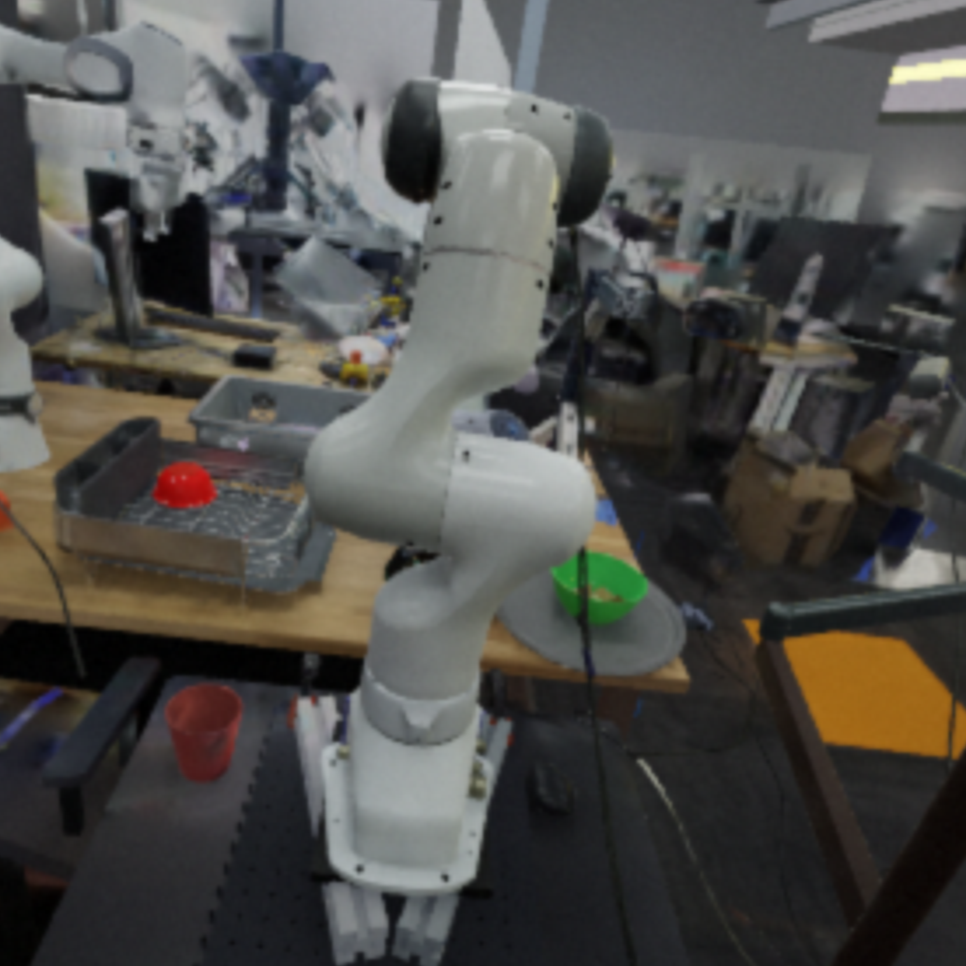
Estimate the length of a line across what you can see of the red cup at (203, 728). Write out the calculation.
Real span ≈ 10.6 cm
Edge pixels: (203, 686), (203, 783)
Apparent span = 783 - 686 = 97 px
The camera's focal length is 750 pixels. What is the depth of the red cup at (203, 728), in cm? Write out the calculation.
Depth = focal length · real span / apparent span = 750 · 10.6 / 97 = 82.0 cm
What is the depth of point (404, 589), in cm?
69.3
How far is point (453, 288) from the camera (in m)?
0.595
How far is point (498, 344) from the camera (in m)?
0.599
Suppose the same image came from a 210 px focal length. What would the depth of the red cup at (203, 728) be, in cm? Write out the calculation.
Depth = focal length · real span / apparent span = 210 · 10.6 / 97 = 22.9 cm
